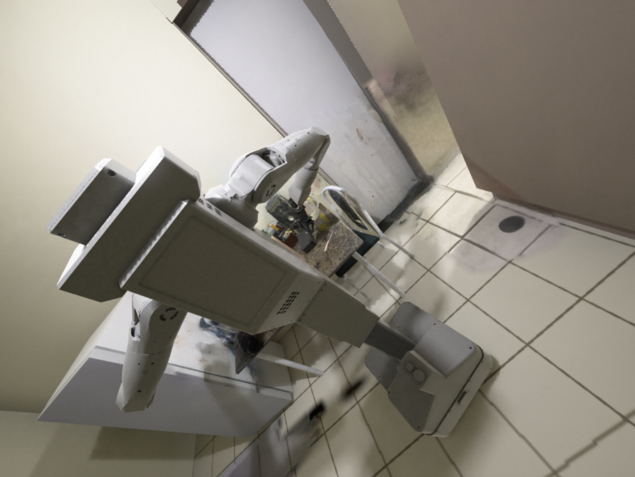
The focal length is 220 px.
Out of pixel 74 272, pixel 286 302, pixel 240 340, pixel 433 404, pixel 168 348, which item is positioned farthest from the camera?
pixel 240 340

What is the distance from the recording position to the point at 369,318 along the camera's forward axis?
953 mm

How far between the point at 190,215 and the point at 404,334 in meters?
1.387

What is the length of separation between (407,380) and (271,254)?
3.267ft

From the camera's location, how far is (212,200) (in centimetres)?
57.3

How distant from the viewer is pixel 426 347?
1.067 metres

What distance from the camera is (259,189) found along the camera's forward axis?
1.972 feet

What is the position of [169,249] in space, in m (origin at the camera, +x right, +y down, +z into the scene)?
(-0.256, 0.019, 0.385)

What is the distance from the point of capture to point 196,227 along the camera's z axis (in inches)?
15.57

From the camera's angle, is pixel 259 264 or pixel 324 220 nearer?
pixel 259 264

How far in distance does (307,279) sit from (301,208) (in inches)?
31.51

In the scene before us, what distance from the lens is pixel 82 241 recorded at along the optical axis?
0.353 m

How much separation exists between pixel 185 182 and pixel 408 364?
97.4cm

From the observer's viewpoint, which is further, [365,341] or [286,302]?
[365,341]

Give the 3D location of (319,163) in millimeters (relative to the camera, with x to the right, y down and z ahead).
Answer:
(7, -346, 1020)

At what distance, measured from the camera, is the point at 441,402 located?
3.224 feet

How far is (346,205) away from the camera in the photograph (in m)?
1.576

